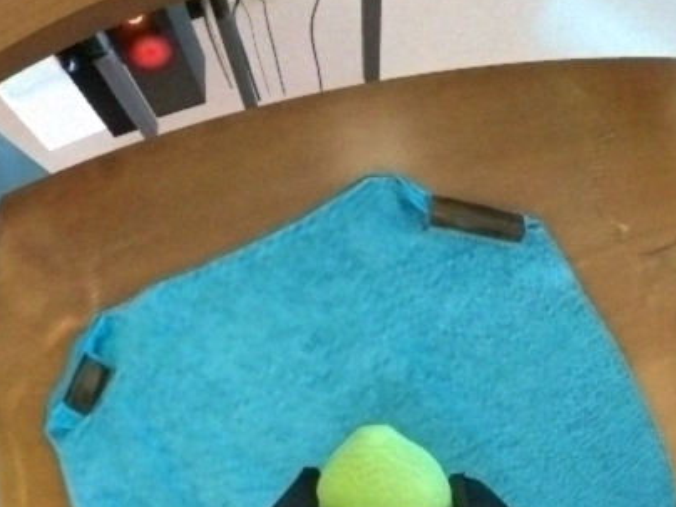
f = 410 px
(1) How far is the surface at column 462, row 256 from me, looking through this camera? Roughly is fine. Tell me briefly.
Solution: The depth is 20cm.
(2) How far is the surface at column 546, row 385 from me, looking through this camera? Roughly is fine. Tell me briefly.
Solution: The depth is 17cm.
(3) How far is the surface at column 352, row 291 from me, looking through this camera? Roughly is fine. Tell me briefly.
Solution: The depth is 19cm.
